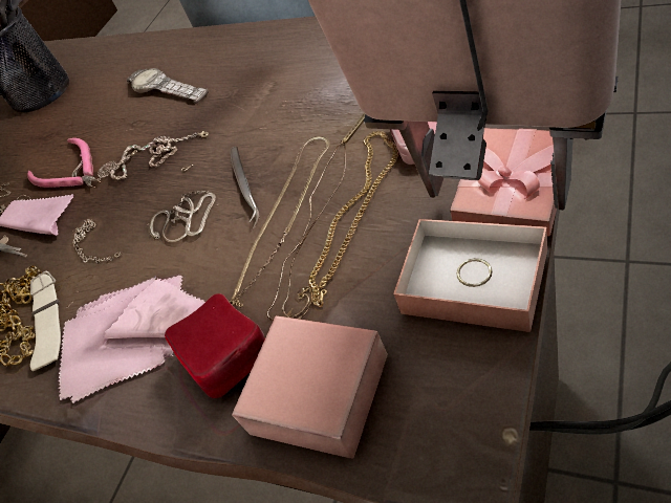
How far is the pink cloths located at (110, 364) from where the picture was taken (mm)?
Its depth is about 478 mm.
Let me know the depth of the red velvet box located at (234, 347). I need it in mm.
It's about 420 mm away.
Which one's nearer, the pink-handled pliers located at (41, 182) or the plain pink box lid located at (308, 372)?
The nearer one is the plain pink box lid.
